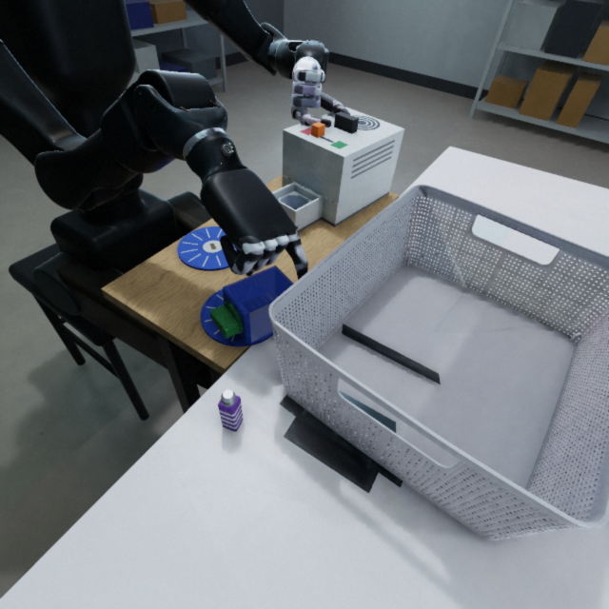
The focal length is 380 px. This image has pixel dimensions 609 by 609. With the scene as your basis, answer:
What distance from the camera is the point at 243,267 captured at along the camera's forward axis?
0.390 m

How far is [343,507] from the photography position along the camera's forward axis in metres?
0.361

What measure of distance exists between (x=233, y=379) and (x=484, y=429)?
0.939 ft

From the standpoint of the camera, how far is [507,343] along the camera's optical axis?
0.500 m

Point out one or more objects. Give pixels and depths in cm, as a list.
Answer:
- desk (176, 317): 51.4 cm
- grey container (534, 384): 45.6 cm
- grey box (310, 208): 65.0 cm
- white box (363, 154): 62.1 cm
- green knob (219, 317): 46.6 cm

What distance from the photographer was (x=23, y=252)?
5.668 ft

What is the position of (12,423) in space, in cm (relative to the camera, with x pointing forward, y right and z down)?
(117.4, -89.9, 36.8)

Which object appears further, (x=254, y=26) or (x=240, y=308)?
(x=254, y=26)

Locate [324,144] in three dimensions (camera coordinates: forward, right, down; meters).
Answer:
(0.614, 0.033, -0.258)

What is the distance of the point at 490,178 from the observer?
2.773ft

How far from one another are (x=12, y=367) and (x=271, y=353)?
128.0 cm

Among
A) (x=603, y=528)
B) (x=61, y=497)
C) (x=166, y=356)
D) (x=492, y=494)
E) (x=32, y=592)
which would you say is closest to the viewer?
(x=492, y=494)

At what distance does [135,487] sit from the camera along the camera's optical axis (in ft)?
1.192

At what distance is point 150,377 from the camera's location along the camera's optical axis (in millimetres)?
1315

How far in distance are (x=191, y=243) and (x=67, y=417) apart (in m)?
0.926

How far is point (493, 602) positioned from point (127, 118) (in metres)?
0.580

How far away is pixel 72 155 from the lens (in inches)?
18.91

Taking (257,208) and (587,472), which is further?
(257,208)
